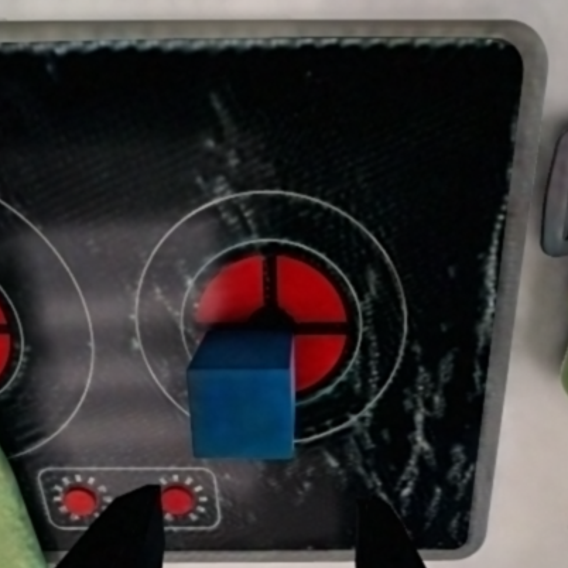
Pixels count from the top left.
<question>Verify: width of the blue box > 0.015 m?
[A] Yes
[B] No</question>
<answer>A</answer>
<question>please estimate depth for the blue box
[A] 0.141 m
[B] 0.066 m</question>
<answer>A</answer>
